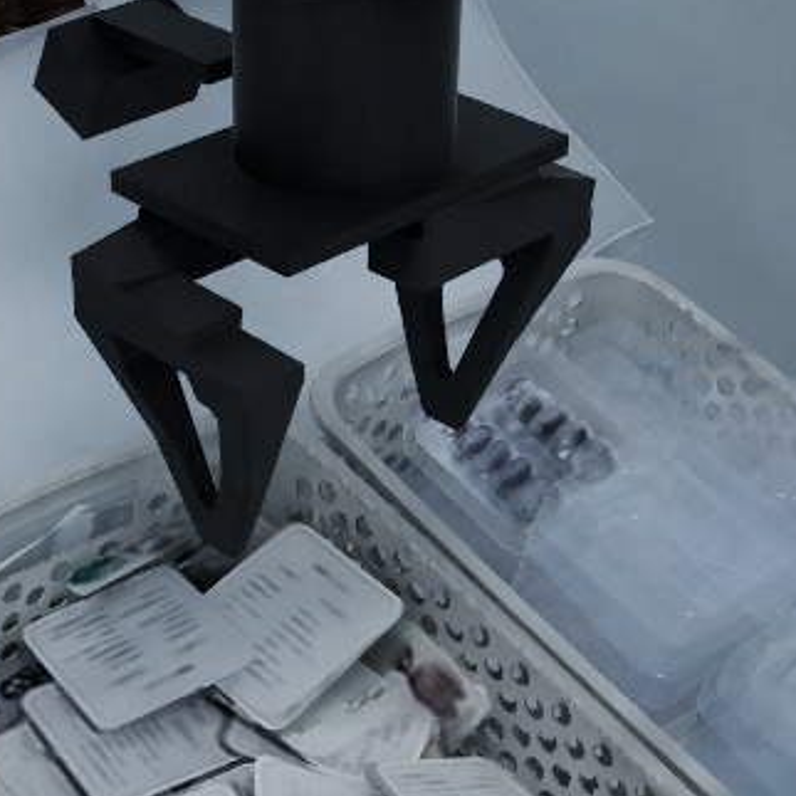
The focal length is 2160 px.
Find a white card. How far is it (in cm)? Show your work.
Position in the image: (285, 629)
Edge pixels: (220, 688), (349, 558)
Size in the image = sqrt((349 - 220)**2 + (688 - 558)**2) = 183 px
Real size ~ 6.8 cm
Depth = focal length * real size / size in the image = 2160 * 6.8 / 183 = 80.3 cm
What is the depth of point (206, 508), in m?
0.571
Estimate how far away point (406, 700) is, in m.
0.766
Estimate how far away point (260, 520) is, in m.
0.811
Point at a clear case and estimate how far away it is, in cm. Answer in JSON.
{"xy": [792, 515], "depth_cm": 71.6}
